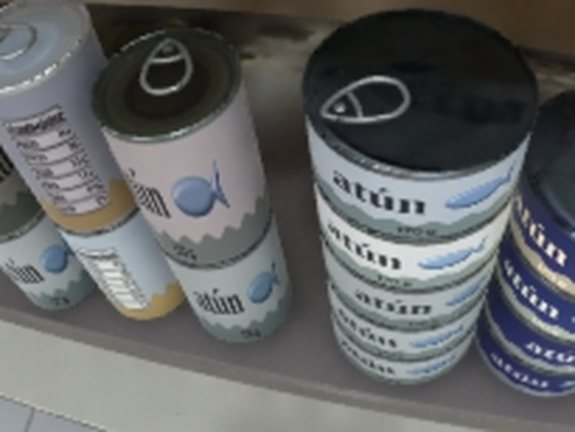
* **the spot at pixel <102, 158> compared to the spot at pixel <551, 251>, nearer:** The spot at pixel <551, 251>
* **depth at the tall fish tin at <178, 122>:** 24.0 centimetres
* **Euclidean the spot at pixel <402, 363>–the tall fish tin at <178, 122>:** 17.2 centimetres
* **the spot at pixel <534, 88> depth:** 21.6 centimetres
* **nearer to lens (the spot at pixel <455, 32> / the spot at pixel <402, 363>):** The spot at pixel <455, 32>
* **distance from camera to the spot at pixel <88, 214>:** 30.4 centimetres
* **distance between the spot at pixel <551, 251> and the spot at pixel <37, 366>:** 68.5 centimetres
* **the spot at pixel <37, 366> depth value:** 76.2 centimetres
